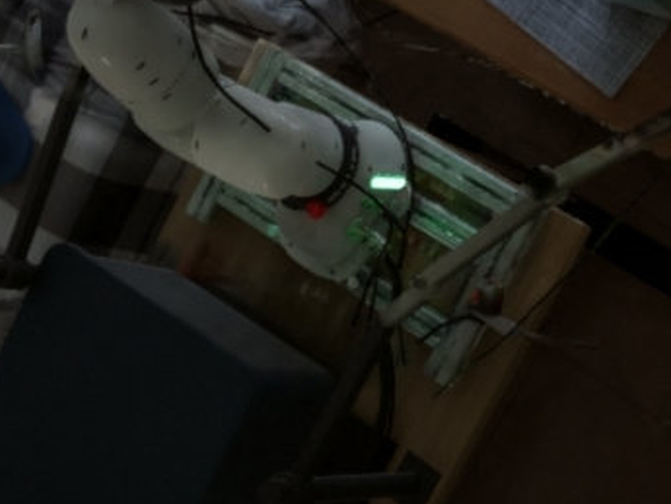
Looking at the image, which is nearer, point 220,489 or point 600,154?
point 600,154

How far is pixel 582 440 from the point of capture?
9.026ft

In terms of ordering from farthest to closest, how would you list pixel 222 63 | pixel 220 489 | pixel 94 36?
pixel 222 63
pixel 220 489
pixel 94 36

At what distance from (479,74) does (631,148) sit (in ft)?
4.332

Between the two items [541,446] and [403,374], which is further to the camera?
[541,446]

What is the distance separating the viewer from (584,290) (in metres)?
2.777

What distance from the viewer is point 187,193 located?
92.89 inches

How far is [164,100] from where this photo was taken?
1.684 meters

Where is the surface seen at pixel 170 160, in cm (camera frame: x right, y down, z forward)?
(-28.3, -15.7, 267.8)

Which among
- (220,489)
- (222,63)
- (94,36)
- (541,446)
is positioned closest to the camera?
(94,36)

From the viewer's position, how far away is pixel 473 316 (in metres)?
2.056

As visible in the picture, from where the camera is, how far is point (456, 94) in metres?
2.948

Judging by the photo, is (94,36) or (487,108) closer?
(94,36)

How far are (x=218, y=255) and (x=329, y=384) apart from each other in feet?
0.960

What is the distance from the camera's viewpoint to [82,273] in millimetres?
2099

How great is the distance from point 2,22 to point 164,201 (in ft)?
1.348

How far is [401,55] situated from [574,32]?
0.877m

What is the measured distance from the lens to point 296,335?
2.235 m

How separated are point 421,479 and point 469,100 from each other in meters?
1.029

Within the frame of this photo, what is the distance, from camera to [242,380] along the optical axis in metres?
1.956

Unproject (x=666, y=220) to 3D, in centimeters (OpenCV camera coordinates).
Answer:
(58.1, -5.4, 271.2)

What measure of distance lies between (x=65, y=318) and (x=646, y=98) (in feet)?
2.761

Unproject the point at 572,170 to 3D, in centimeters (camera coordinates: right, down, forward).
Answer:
(25.3, -8.7, 164.8)
